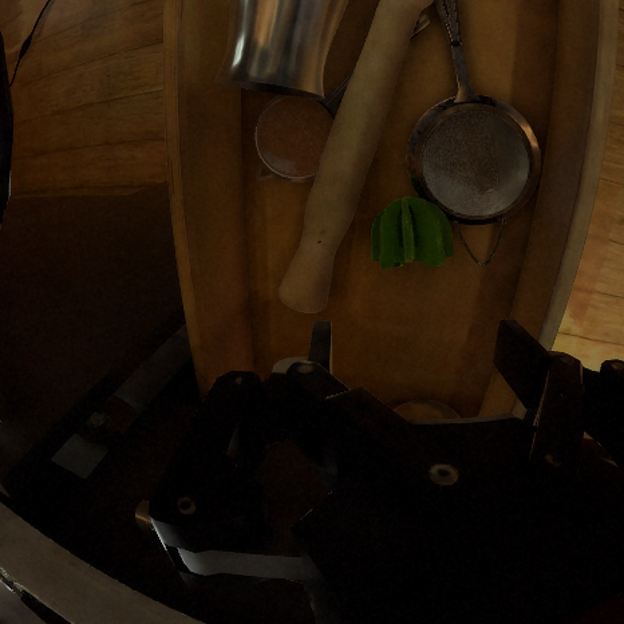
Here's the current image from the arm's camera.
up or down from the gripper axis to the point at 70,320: down
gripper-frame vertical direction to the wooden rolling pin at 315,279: down
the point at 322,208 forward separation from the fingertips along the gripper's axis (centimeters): 13
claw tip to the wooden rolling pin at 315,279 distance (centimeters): 15
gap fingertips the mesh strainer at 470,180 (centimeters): 11
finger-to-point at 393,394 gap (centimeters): 23
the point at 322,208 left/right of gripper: left
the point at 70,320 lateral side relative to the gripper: left
